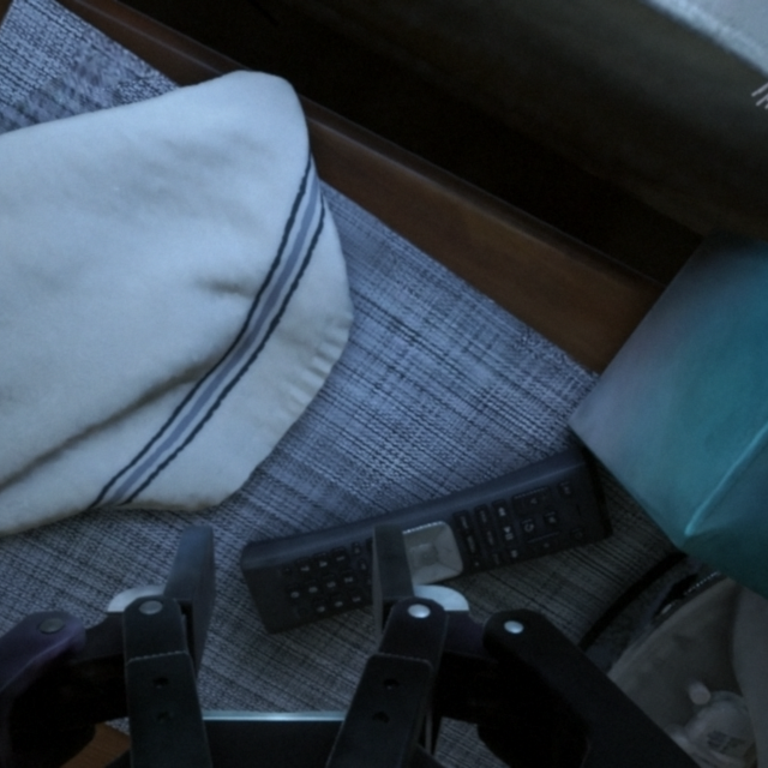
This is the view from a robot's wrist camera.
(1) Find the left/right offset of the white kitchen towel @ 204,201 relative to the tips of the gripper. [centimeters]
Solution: left: 4.6 cm
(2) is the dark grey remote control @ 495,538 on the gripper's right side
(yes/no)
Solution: yes
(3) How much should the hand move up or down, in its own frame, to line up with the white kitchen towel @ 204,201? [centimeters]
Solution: up: 7.5 cm
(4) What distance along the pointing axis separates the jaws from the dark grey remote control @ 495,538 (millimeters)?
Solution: 182 mm
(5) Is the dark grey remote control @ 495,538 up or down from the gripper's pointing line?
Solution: down
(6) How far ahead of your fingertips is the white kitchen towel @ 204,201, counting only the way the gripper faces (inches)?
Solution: 7.6 in
